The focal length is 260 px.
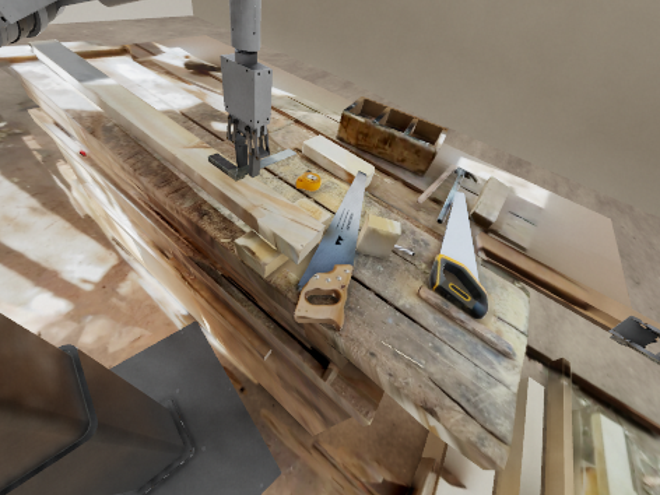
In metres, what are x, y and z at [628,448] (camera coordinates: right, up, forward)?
(1.274, -0.869, 1.326)

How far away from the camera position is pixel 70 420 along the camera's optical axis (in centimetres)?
27.4

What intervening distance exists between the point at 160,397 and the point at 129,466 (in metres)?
0.362

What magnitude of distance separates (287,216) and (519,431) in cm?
154.5

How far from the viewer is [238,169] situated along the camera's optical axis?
0.571 metres

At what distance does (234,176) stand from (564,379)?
2001 mm

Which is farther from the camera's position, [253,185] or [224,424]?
[224,424]

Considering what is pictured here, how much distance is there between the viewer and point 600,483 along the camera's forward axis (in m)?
1.230

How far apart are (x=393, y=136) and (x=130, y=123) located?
0.881 metres

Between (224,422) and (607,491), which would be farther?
(607,491)

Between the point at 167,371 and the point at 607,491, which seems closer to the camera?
the point at 167,371

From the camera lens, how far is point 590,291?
0.817 meters

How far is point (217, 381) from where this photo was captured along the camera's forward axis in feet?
2.836

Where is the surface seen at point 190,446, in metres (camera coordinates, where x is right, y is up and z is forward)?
(-0.418, -0.570, 0.738)

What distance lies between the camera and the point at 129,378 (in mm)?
800

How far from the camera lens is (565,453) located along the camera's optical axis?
4.454ft

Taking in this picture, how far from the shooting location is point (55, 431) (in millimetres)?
255
